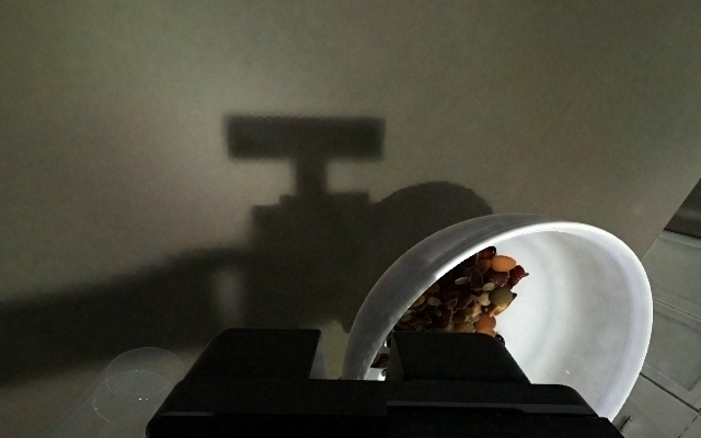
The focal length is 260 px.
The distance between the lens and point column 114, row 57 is 0.137 m.
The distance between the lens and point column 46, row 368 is 0.173 m.
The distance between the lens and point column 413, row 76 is 0.185 m.
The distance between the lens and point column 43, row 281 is 0.158 m.
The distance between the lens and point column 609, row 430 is 0.032 m.
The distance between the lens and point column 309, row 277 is 0.209 m.
